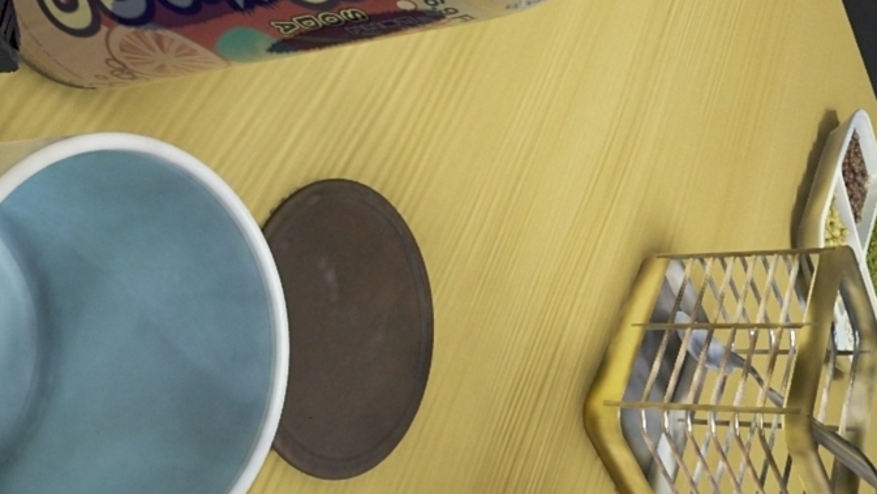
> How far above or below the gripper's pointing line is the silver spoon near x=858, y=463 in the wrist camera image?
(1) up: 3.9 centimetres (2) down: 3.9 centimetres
2
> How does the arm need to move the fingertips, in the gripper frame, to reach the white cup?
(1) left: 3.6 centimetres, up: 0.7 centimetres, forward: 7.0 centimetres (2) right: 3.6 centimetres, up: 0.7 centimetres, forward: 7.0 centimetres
1
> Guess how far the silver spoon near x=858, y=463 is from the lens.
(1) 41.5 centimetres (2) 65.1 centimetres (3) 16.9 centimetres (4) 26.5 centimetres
1
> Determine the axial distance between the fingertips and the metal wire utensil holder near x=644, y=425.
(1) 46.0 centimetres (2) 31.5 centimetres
2
